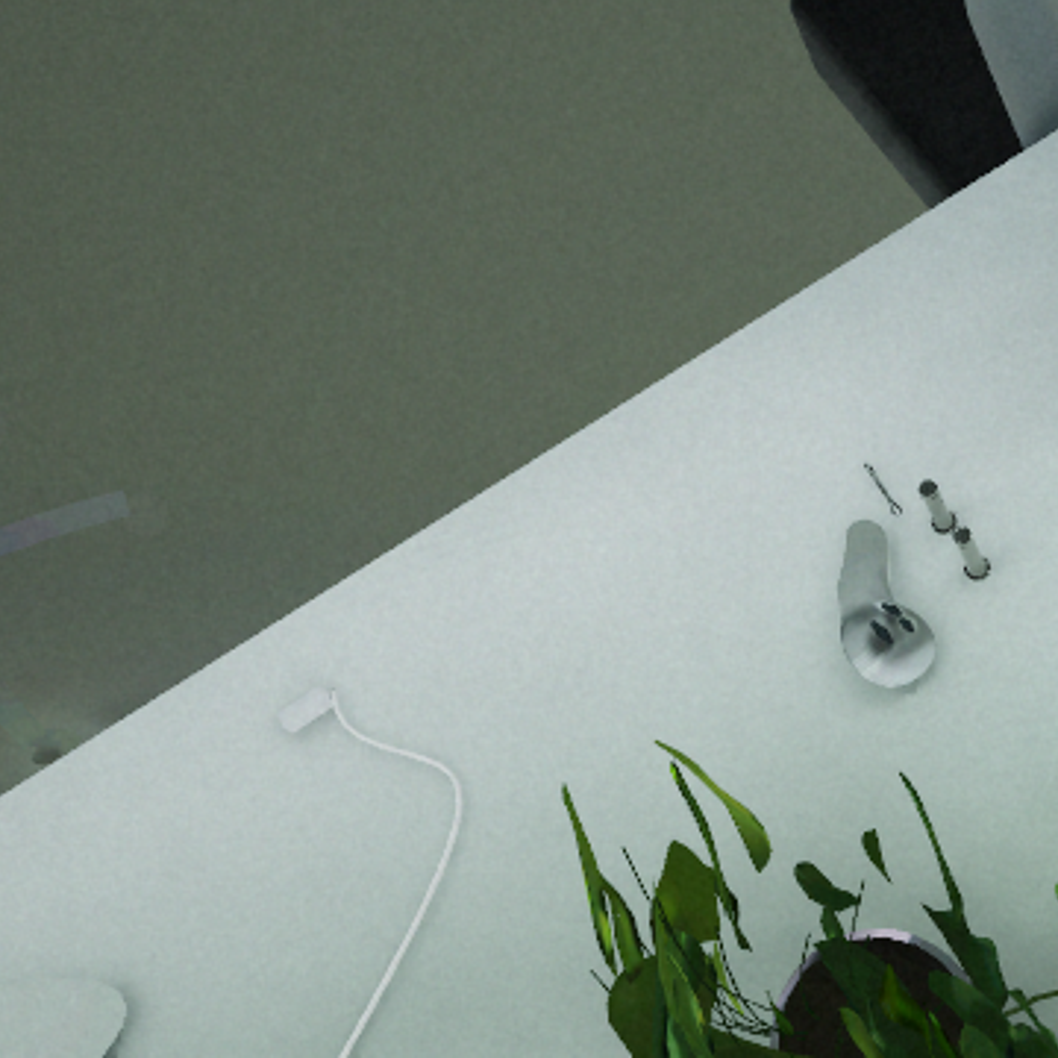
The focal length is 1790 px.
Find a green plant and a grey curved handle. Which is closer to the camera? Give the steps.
Green plant: pixel (656, 1000), depth ≈ 95.0 cm
Grey curved handle: pixel (891, 642), depth ≈ 125.1 cm
Comparison: 95.0 < 125.1
Closer to the camera: green plant
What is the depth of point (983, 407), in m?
1.355
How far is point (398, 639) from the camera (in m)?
1.415
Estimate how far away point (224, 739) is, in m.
1.422
